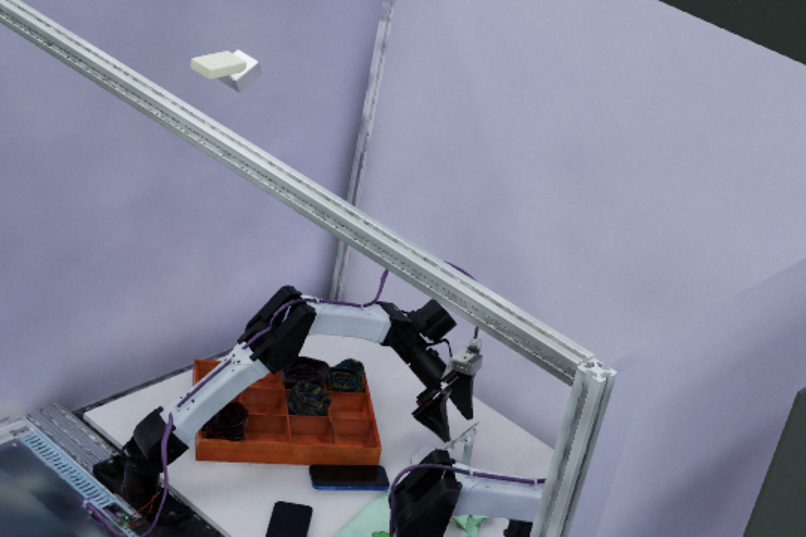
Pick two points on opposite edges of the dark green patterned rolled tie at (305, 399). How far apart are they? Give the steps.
Real size ≈ 8.8 cm
Edges: (285, 399), (330, 399)
Size in pixels = 330 - 285 = 45 px
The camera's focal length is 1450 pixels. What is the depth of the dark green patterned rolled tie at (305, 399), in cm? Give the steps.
Distance = focal length × real size / size in pixels = 1450 × 8.8 / 45 = 283.6 cm
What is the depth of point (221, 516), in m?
2.573
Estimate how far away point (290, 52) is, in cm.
279.6
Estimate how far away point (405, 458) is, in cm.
281.0
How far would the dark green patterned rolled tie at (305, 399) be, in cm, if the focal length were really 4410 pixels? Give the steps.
Distance = focal length × real size / size in pixels = 4410 × 8.8 / 45 = 862.4 cm
